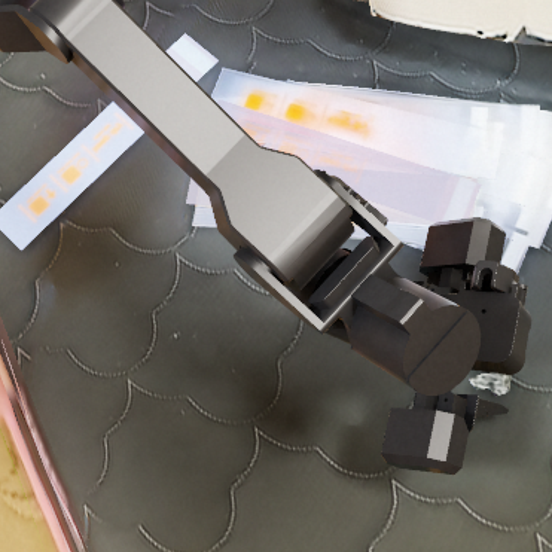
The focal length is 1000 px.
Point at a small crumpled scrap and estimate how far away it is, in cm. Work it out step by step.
Location: (499, 386)
Edges: (470, 379), (510, 386)
Size in pixels = sqrt((510 - 470)**2 + (386 - 379)**2) = 41 px
Actual size ~ 3.2 cm
Depth = focal length * actual size / size in pixels = 1000 * 3.2 / 41 = 78.0 cm
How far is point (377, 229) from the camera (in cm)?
61.9
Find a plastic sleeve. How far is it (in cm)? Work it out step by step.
Location: (341, 121)
Edges: (214, 90), (485, 155)
Size in pixels = sqrt((485 - 214)**2 + (155 - 90)**2) = 279 px
Actual size ~ 24.9 cm
Depth = focal length * actual size / size in pixels = 1000 * 24.9 / 279 = 89.2 cm
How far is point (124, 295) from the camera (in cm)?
86.2
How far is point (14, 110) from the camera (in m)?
0.931
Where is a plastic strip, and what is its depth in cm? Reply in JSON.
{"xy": [46, 201], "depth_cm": 89.2}
